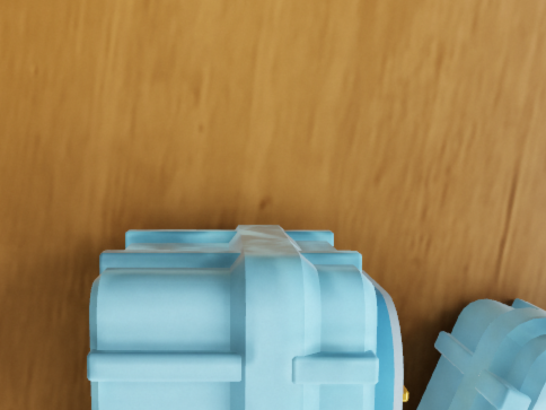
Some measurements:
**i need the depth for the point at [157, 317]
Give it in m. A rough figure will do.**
0.12 meters

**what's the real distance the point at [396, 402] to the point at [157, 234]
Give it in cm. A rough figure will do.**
7 centimeters

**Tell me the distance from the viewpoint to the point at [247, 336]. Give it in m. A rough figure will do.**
0.12 meters

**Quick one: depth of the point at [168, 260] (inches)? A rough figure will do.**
5 inches

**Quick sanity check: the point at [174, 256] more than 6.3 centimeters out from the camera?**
yep

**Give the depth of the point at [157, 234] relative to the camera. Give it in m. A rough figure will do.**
0.16 meters

